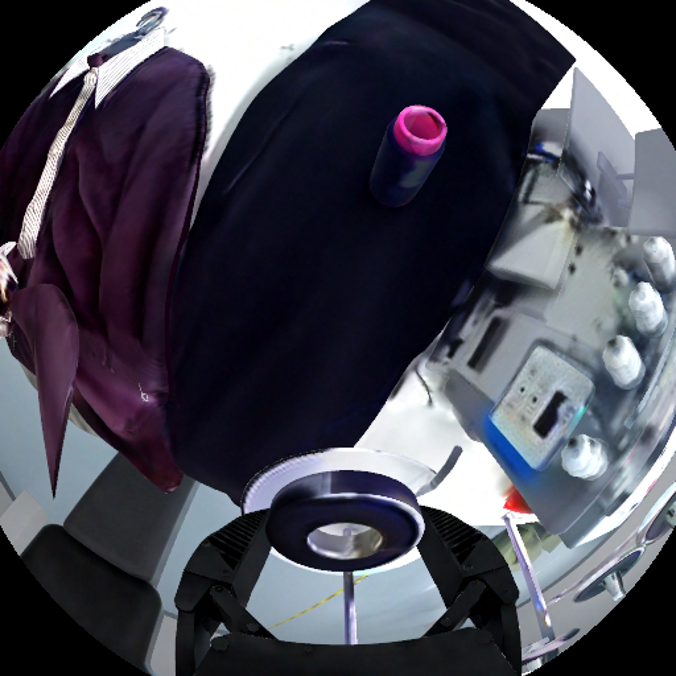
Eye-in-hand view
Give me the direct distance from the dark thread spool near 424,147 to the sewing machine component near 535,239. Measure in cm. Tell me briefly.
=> Roughly 13.7 cm.
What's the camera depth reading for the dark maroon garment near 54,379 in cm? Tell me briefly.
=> Depth: 11.1 cm.
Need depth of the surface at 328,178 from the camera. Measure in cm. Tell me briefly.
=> It's 18.7 cm away.
